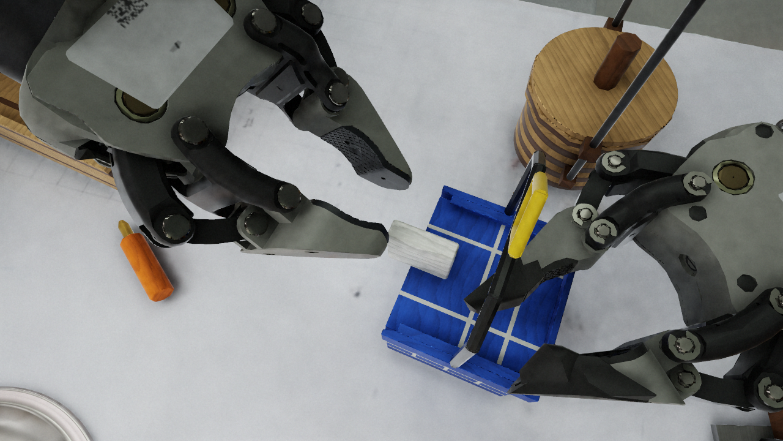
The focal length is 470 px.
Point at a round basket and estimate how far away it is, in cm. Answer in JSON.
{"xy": [585, 105], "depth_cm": 25.5}
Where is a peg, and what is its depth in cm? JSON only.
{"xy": [159, 286], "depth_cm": 27.2}
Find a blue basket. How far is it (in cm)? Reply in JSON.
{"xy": [479, 368], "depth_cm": 19.9}
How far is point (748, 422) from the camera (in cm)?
25.3
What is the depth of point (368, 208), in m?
0.30
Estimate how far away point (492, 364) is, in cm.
20.0
